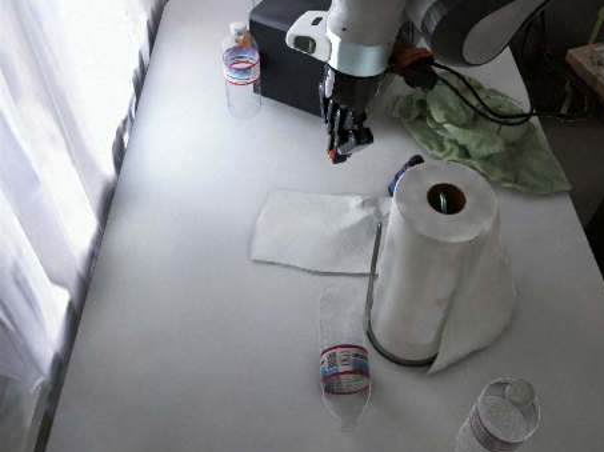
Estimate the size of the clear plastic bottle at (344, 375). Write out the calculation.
Actual size ≈ 19.0 cm
Endpoints: (341, 284), (347, 431)
Apparent size = sqrt((347 - 341)^2 + (431 - 284)^2) = 147 px
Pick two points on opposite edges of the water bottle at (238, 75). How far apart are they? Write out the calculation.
Actual size ≈ 6.1 cm
Endpoints: (225, 77), (259, 74)
Apparent size = sqrt((259 - 225)^2 + (77 - 74)^2) = 34 px
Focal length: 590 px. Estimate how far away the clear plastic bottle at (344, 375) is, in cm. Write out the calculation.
Depth = focal length * actual size / apparent size = 590 * 19.0 / 147 = 76.3 cm
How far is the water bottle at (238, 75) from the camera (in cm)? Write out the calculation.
Depth = focal length * actual size / apparent size = 590 * 6.1 / 34 = 105.9 cm
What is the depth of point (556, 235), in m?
0.987
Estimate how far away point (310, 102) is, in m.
1.102
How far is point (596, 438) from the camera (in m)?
0.767
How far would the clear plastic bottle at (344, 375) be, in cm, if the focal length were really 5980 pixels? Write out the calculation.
Depth = focal length * actual size / apparent size = 5980 * 19.0 / 147 = 772.9 cm
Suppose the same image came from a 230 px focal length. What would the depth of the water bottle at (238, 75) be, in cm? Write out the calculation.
Depth = focal length * actual size / apparent size = 230 * 6.1 / 34 = 41.3 cm
